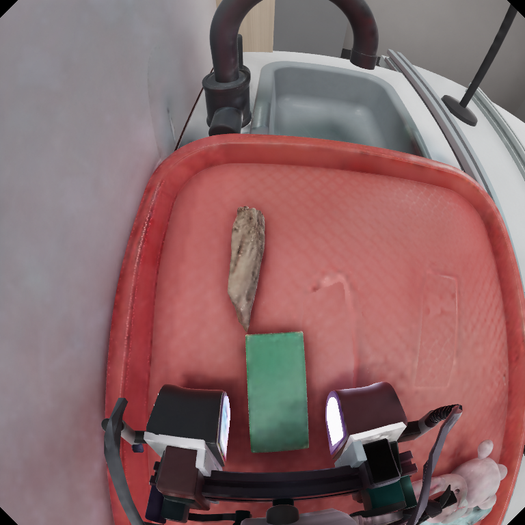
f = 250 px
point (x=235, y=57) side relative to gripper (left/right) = left
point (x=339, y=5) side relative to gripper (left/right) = right
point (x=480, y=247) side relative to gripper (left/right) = right
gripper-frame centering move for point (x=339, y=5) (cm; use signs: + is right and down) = 4, -22
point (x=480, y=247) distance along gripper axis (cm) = 7
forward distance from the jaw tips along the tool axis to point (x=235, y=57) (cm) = 12
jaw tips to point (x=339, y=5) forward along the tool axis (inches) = 4
